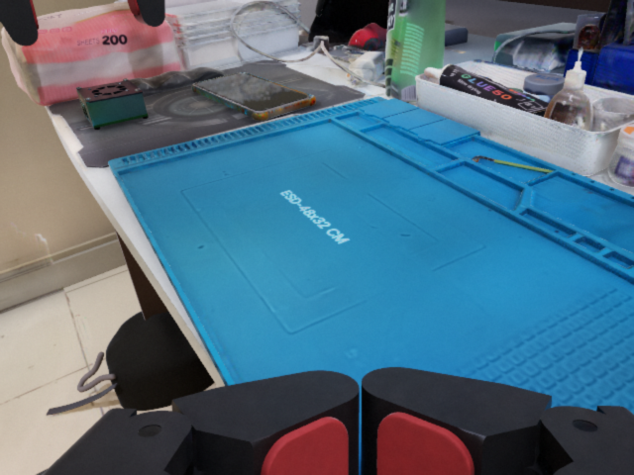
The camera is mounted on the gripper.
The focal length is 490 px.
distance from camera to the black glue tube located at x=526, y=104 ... 445 millimetres
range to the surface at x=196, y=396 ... 151 millimetres
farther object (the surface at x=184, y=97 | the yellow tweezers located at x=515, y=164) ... The surface at x=184, y=97
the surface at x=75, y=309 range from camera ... 1612 millimetres
